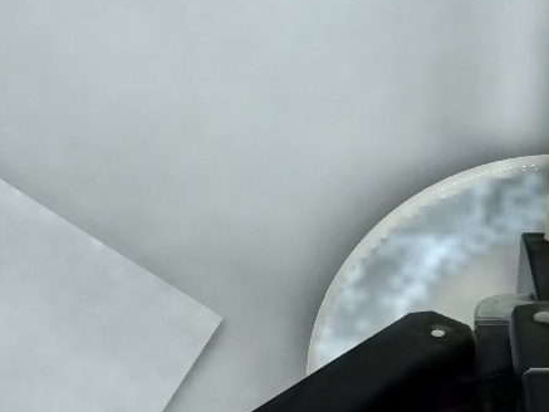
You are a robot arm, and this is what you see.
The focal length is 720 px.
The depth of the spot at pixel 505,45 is 6.5 inches.
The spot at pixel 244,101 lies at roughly 7.2 inches from the camera.
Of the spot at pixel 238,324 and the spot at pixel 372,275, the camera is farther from the spot at pixel 238,324.
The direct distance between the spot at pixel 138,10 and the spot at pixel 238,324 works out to 3.3 inches.
